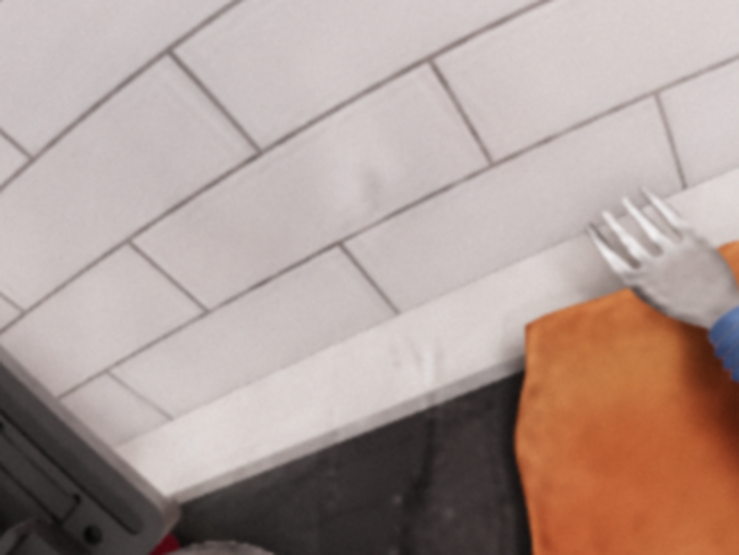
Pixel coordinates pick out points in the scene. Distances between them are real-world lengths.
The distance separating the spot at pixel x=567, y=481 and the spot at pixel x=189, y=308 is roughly 0.128 m.
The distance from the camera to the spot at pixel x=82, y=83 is 0.156 m.
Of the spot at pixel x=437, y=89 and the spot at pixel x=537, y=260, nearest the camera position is the spot at pixel x=437, y=89.
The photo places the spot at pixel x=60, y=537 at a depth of 0.091 m.
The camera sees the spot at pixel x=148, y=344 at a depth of 0.221 m.
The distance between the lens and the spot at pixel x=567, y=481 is 0.141 m.
